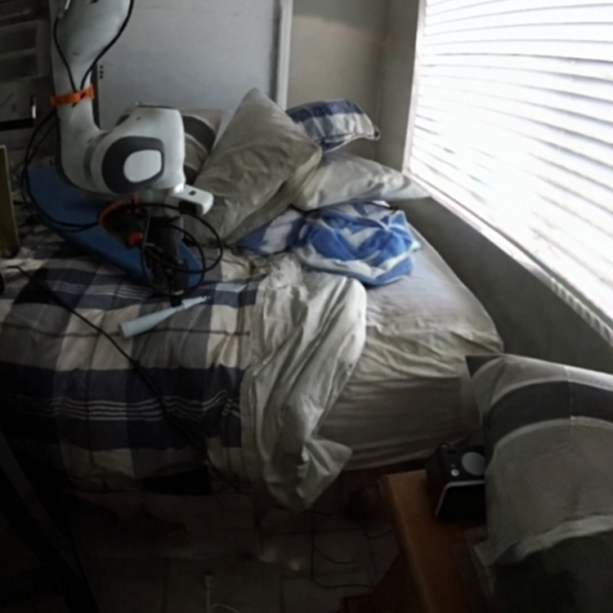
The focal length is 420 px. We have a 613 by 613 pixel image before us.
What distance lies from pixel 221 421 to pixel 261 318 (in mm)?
215

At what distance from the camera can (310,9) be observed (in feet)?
5.536

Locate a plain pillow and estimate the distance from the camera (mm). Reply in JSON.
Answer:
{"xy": [263, 178], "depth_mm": 1001}

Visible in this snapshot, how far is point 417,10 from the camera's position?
1.397 meters

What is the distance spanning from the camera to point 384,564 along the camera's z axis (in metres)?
1.005

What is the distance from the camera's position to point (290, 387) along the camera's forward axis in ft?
2.373

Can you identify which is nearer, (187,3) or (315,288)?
(315,288)

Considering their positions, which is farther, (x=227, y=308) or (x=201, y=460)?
(x=227, y=308)

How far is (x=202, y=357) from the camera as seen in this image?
744 millimetres

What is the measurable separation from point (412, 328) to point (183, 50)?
1809mm

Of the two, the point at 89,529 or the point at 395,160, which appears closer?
the point at 89,529

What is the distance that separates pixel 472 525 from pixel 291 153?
0.881 meters

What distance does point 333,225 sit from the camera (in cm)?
112.3

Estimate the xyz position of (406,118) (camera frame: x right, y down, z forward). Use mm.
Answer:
(447, -812, 1653)

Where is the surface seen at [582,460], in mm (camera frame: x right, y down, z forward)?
(292, 166, 353)

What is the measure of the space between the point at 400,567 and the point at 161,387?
53.8 centimetres

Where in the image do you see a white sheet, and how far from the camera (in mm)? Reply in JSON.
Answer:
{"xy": [291, 404], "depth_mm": 703}

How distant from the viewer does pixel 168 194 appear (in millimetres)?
614

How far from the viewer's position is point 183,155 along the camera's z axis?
0.613m

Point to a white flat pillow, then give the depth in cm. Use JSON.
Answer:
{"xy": [342, 180], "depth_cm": 116.1}
